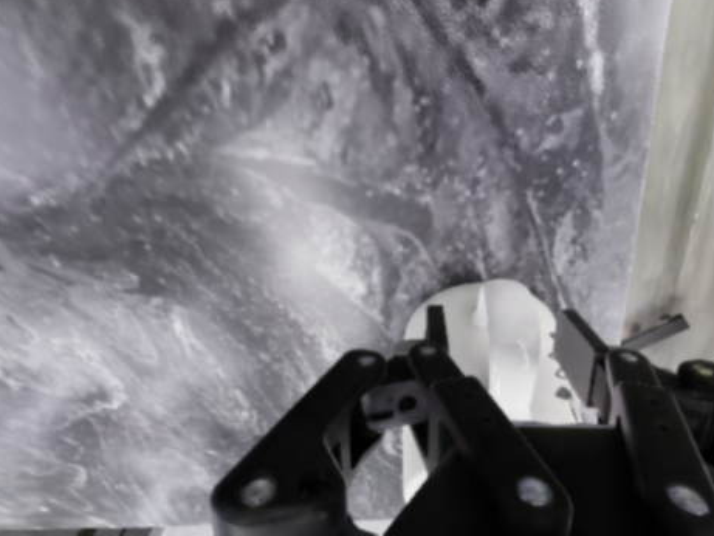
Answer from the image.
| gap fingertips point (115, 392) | 341 millimetres |
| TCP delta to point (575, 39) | 29 millimetres to the right, 115 millimetres up and 26 millimetres forward |
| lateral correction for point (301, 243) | left |
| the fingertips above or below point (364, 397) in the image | above |
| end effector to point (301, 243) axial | 65 millimetres |
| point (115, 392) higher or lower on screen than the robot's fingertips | lower |
